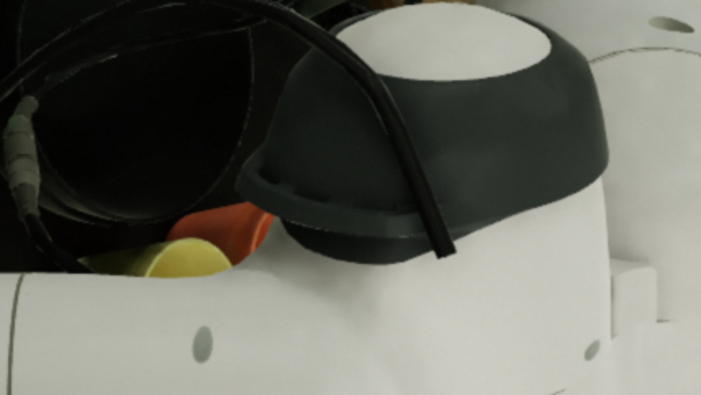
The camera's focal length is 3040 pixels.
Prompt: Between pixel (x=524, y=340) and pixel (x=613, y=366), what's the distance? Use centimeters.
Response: About 6.8 cm

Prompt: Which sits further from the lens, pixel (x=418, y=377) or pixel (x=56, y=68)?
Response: Pixel (x=56, y=68)

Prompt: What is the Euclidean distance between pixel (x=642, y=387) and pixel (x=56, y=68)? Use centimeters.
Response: About 68.2 cm

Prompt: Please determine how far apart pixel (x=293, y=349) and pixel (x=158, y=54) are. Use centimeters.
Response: About 80.6 cm

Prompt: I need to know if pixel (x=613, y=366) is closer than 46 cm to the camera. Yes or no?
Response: No

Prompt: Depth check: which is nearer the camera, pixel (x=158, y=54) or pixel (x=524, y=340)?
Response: Pixel (x=524, y=340)

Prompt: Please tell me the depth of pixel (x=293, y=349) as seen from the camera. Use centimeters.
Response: About 87.7 cm

